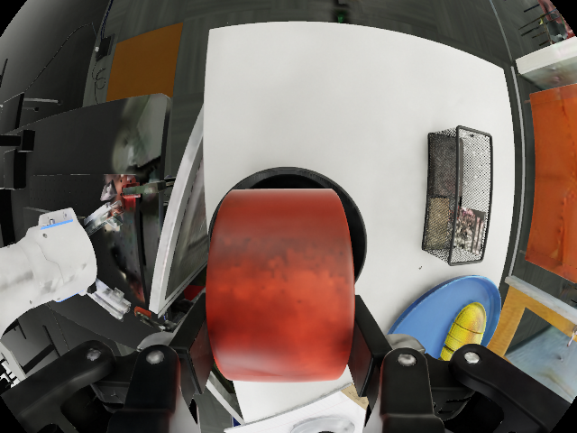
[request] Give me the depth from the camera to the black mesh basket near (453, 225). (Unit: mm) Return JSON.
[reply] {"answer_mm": 198}
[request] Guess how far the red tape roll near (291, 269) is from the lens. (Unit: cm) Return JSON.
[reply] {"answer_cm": 7.2}
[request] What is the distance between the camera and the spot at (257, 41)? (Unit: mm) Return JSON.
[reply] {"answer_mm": 224}
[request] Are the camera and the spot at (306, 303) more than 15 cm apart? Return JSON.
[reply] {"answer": false}
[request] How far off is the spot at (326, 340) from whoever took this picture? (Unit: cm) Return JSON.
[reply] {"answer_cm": 6.8}
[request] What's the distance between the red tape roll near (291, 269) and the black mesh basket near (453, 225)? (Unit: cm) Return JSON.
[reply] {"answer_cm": 21.1}
